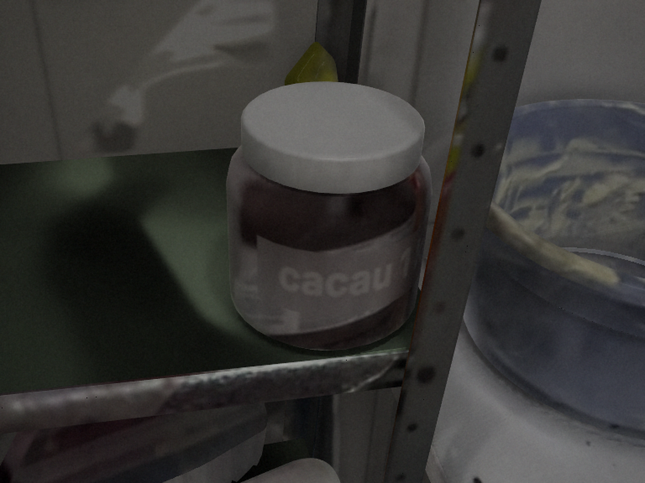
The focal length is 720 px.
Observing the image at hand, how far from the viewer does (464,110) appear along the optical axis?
33.1cm

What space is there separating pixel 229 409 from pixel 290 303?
1.311ft

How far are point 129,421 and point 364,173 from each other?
0.47 meters

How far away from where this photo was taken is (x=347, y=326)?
0.39m

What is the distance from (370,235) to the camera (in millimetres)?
361

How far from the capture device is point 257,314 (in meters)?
0.40

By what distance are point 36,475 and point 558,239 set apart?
1.767 ft

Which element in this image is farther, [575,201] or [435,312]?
[575,201]

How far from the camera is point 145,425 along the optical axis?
0.71 metres

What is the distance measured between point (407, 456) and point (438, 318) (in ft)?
0.38

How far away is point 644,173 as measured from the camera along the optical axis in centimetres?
66.6

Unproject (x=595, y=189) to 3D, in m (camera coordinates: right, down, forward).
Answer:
(0.261, -0.049, 0.687)

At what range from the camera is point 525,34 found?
0.32 meters

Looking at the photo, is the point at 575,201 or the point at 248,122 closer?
the point at 248,122

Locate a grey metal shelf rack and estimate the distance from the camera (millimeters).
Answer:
(443,272), 384 millimeters

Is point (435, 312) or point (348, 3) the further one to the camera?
point (348, 3)

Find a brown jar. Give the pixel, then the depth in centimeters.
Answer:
(338, 286), 37.5 centimeters

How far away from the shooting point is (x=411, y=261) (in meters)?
0.39

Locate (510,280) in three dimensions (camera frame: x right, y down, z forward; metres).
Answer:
(0.132, 0.027, 0.506)
